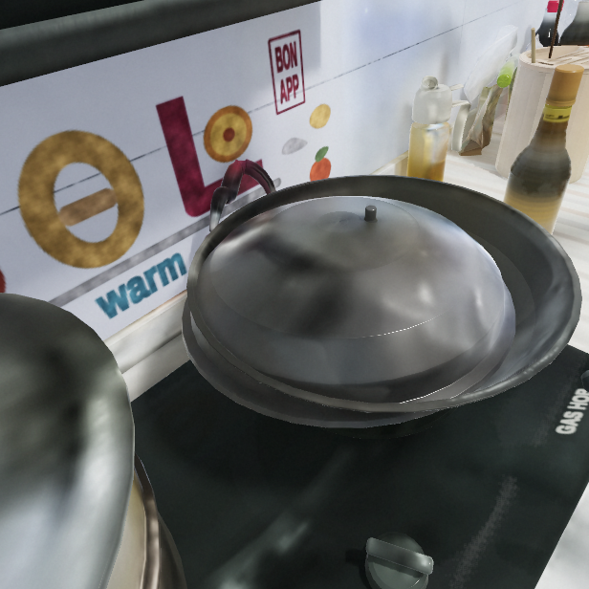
* **viewer distance to the brown bottle seen at column 532, row 169:** 61.2 centimetres
* **distance from the surface at column 364, row 399 to the brown bottle seen at column 532, row 169:** 47.7 centimetres
* **the surface at column 469, row 194 z-depth:** 50.8 centimetres
* **more remote of the surface at column 312, row 416 and the surface at column 50, row 470:** the surface at column 312, row 416
* **nearer of the surface at column 65, row 508 and the surface at column 468, row 196:** the surface at column 65, row 508
* **point-to-point distance the surface at column 50, row 470–the surface at column 65, row 508:** 2.1 centimetres
* **straight-line distance the surface at column 413, row 180 to the surface at column 468, row 196:** 6.9 centimetres
* **estimated depth of the surface at column 413, row 180:** 54.2 centimetres
